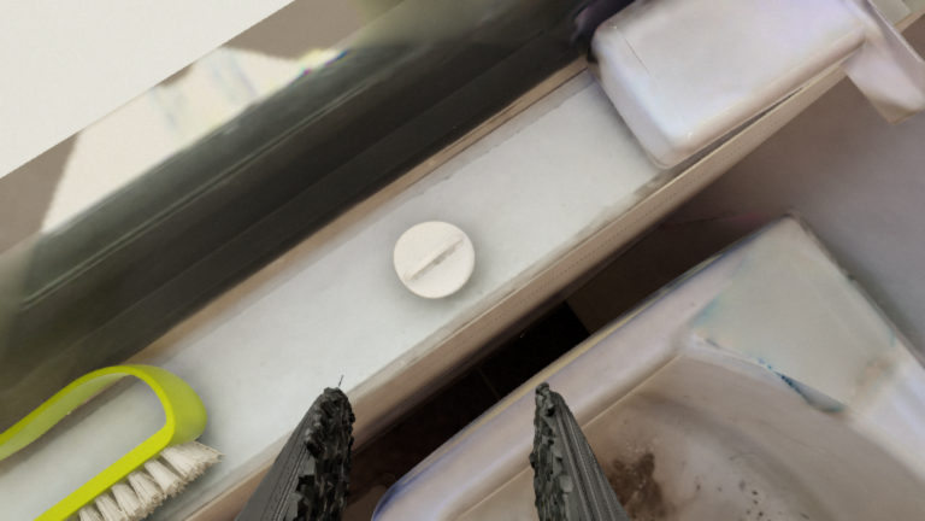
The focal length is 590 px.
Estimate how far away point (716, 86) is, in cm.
19.1
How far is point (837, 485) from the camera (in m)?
0.506
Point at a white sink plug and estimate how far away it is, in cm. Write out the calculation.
Location: (435, 259)
Endpoints: (394, 260), (474, 260)
Size in the image = 474 - 394 = 80 px
True size ≈ 2.6 cm
Depth = focal length × true size / size in the image = 590 × 2.6 / 80 = 19.2 cm
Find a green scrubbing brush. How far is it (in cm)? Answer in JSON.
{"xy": [111, 490], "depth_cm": 17.8}
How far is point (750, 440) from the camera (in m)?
0.571
